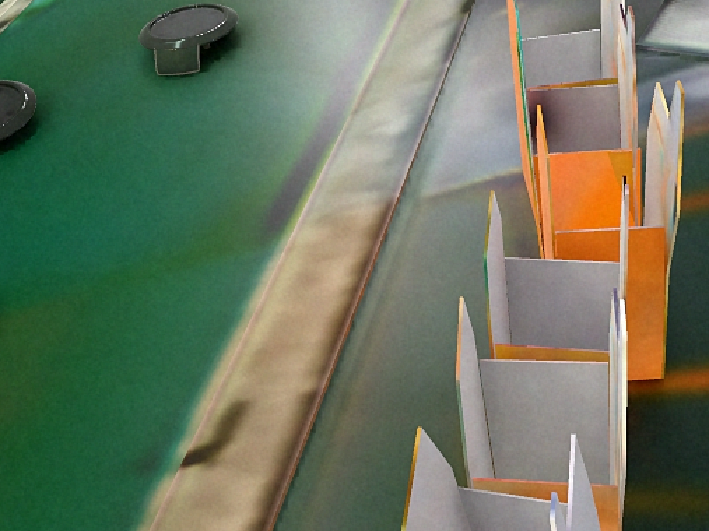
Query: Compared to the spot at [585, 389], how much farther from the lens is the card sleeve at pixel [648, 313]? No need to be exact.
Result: Roughly 3 inches farther from the camera.
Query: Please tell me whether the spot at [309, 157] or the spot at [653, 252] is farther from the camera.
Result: It's the spot at [309, 157].
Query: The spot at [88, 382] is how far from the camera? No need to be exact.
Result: Depth: 23 inches.
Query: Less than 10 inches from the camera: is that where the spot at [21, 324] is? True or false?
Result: false
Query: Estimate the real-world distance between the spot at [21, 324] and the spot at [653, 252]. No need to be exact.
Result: ~15 inches
